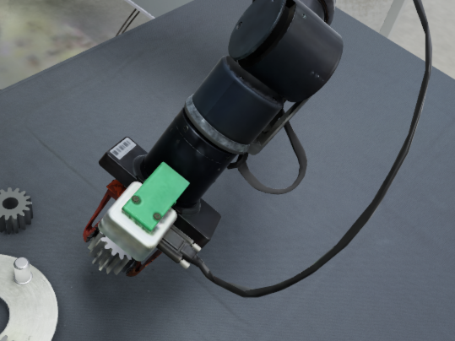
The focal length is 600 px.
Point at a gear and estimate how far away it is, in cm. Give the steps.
Pixel: (17, 209)
Endpoints: (7, 189), (14, 231)
Apparent span = sqrt((14 - 7)**2 + (231 - 189)**2) = 43 px
Physical span ~ 4.4 cm
Distance from the camera = focal length * physical span / apparent span = 600 * 4.4 / 43 = 61.4 cm
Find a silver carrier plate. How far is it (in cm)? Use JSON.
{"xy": [26, 320], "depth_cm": 54.9}
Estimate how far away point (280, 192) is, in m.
0.488
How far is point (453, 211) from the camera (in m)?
0.739
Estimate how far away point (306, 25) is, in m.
0.413
